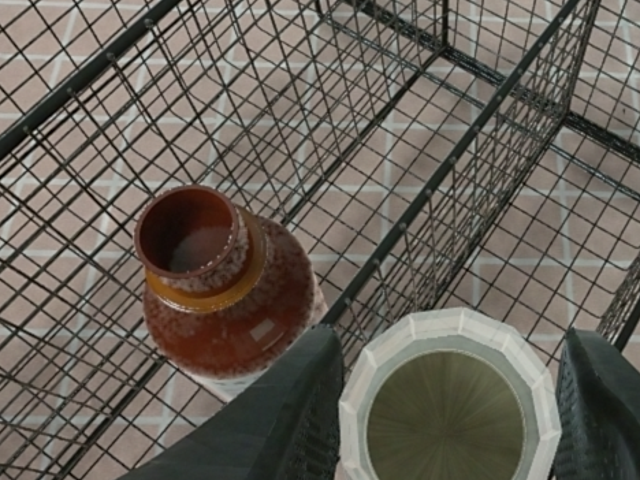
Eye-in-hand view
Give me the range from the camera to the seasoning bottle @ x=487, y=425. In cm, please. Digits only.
12.9
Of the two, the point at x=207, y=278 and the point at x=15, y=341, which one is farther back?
point at x=15, y=341
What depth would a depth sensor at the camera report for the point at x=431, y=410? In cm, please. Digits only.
13.2
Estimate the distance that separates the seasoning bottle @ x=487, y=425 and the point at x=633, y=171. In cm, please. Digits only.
27.9
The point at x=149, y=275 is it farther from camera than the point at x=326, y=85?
no
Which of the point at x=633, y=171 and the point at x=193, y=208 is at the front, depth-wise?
point at x=193, y=208
